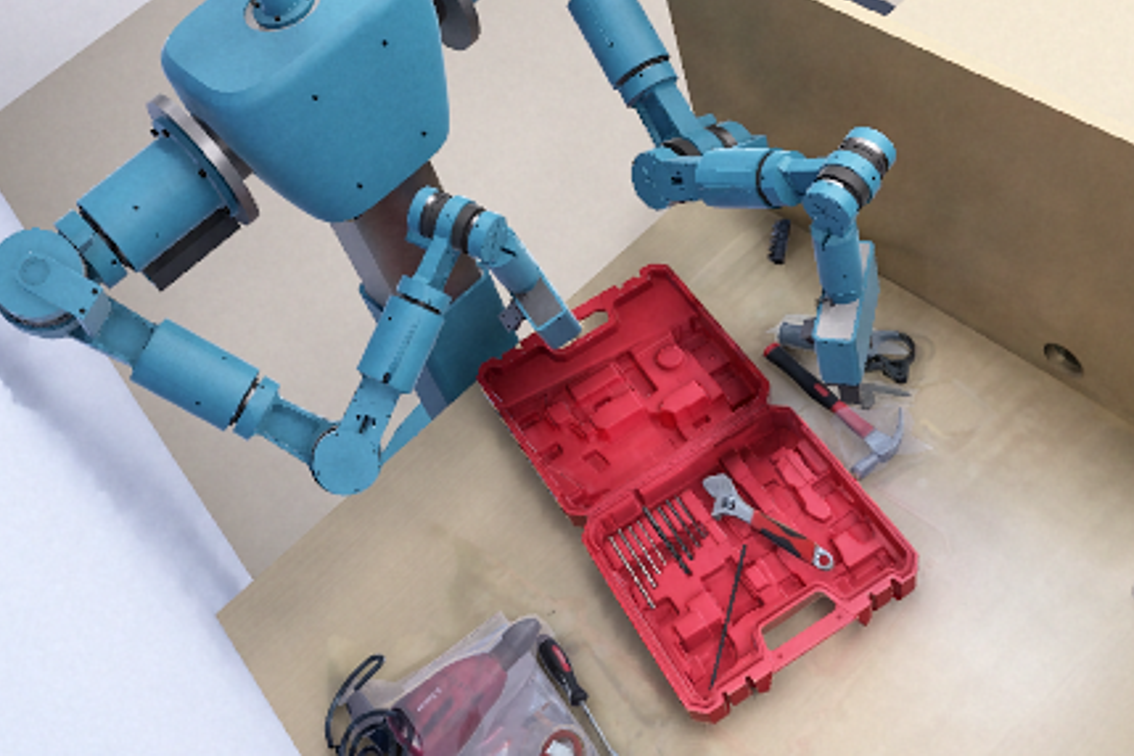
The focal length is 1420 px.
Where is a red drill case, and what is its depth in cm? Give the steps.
Location: (590, 397)
Edge pixels: (587, 551), (797, 417)
Apparent size = sqrt((797 - 587)^2 + (551 - 417)^2) = 249 px
True size ≈ 30.5 cm
Depth = focal length * true size / apparent size = 1420 * 30.5 / 249 = 173.9 cm
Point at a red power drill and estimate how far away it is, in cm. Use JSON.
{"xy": [434, 712], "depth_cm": 157.6}
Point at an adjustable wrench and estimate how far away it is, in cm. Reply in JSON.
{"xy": [770, 527], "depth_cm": 164.4}
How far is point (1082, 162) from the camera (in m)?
1.396
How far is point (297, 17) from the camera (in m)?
1.537
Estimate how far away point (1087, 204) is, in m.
1.435
